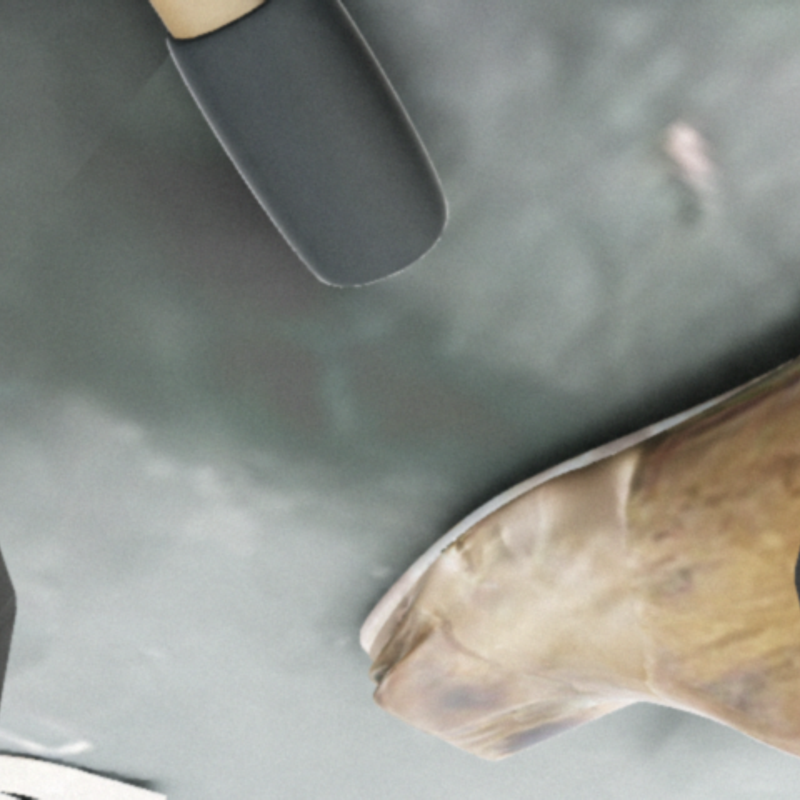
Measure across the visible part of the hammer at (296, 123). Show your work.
Real size ≈ 3.3 cm
Edge pixels: (232, 161), (383, 73)
Apparent size = √((383 − 232)² + (161 − 73)²) = 175 px
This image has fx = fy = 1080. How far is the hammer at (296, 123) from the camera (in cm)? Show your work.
Distance from the camera = focal length × real size ÷ apparent size = 1080 × 3.3 ÷ 175 = 20.4 cm
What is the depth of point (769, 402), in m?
0.259
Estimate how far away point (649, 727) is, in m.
0.402
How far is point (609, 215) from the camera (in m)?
0.245
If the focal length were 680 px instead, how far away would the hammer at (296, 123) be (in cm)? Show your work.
Distance from the camera = focal length × real size ÷ apparent size = 680 × 3.3 ÷ 175 = 12.8 cm
